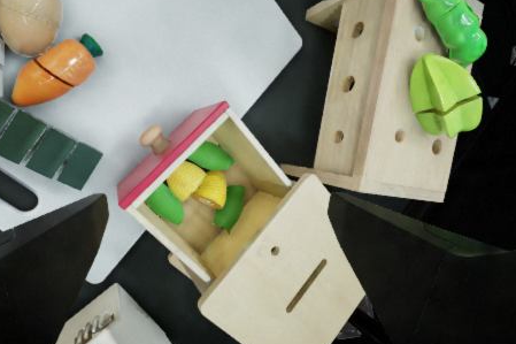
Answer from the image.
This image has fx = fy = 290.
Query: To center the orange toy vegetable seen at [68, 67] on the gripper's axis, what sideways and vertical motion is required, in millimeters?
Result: Go 114 mm left and 45 mm up.
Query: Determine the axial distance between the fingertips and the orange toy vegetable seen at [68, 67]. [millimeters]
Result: 153 mm along the approach axis.
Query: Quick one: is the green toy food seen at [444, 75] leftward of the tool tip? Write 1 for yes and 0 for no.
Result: 0
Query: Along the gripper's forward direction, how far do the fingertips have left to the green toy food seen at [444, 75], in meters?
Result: 0.138 m.
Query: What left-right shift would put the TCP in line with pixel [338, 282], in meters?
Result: I'd say 0.120 m right.
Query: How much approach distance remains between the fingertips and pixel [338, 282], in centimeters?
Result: Around 11.5 cm to go.
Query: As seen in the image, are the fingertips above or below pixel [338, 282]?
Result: The fingertips appear above pixel [338, 282] in the image.
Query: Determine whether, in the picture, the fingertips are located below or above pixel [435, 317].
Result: In the picture, the fingertips are above pixel [435, 317].
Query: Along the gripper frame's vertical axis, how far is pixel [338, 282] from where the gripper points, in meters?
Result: You'd move 0.154 m down.
